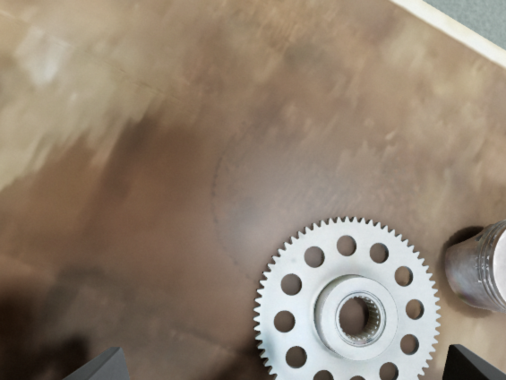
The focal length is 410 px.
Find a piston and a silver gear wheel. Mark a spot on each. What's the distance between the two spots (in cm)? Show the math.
Piston: at (504, 278), depth ~ 20.2 cm
Silver gear wheel: at (386, 335), depth ~ 21.3 cm
Offset in the image plane ~ 6.3 cm
Depth offset = 21.3 - 20.2 = 1.1 cm
Total distance = sqrt(offset in the image plane**2 + depth offset**2) = sqrt(6.3**2 + 1.1**2) = 6.4 cm
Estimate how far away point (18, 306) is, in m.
0.192
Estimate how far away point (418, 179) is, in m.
0.242
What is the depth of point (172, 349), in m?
0.204
